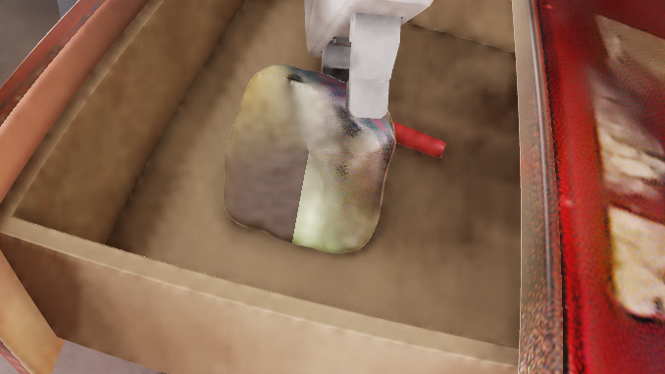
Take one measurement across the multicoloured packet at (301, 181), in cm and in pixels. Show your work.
True size ≈ 10.4 cm
Edge pixels: (287, 241), (328, 75)
Size in the image = √((328 - 287)² + (241 - 75)²) = 171 px
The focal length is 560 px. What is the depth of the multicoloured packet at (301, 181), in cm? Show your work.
Distance = focal length × true size / size in the image = 560 × 10.4 / 171 = 34.1 cm
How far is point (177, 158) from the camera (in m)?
0.348
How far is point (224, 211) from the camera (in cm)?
33.0
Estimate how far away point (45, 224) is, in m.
0.226
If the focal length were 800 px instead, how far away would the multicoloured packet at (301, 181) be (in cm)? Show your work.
Distance = focal length × true size / size in the image = 800 × 10.4 / 171 = 48.7 cm
